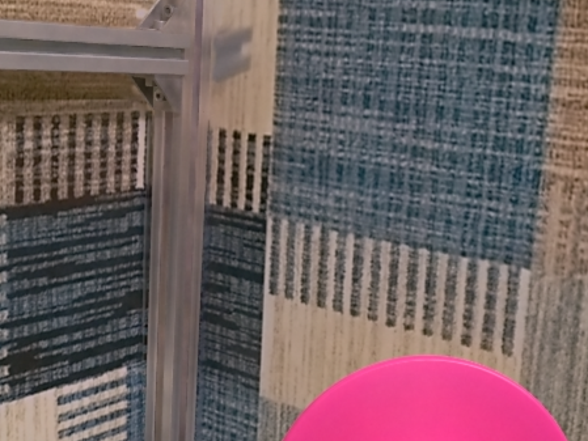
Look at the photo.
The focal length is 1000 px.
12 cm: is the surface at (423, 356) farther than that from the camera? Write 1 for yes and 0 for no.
1

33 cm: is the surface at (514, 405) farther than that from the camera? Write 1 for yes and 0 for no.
0

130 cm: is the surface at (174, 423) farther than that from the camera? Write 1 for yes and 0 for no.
0

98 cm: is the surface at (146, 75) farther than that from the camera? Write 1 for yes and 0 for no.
0

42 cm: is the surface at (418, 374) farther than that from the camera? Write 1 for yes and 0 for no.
0

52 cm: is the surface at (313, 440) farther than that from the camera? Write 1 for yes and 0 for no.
0

